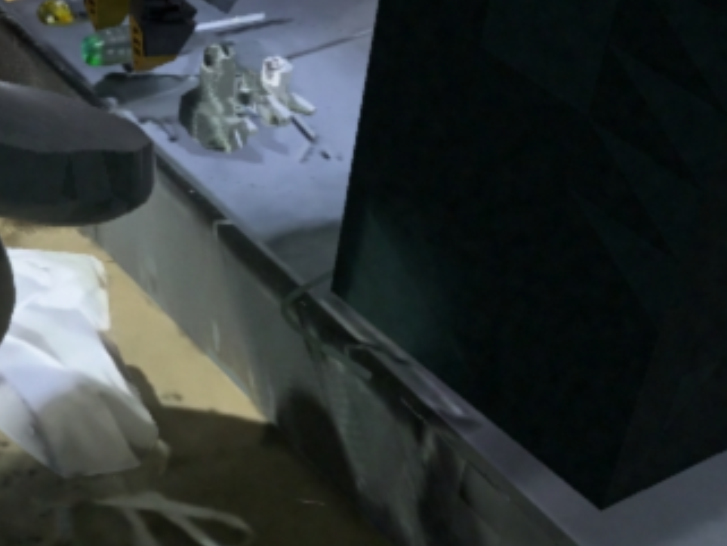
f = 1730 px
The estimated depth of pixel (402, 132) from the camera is 1.27 meters.
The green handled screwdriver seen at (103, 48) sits 1.59 meters from the camera.
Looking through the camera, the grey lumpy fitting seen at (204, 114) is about 1.53 meters away.
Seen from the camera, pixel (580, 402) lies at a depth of 1.22 meters.
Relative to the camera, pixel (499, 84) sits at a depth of 1.18 meters.
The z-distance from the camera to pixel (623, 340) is 1.17 meters.
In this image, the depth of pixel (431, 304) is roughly 1.31 meters.
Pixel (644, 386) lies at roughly 1.17 meters from the camera.
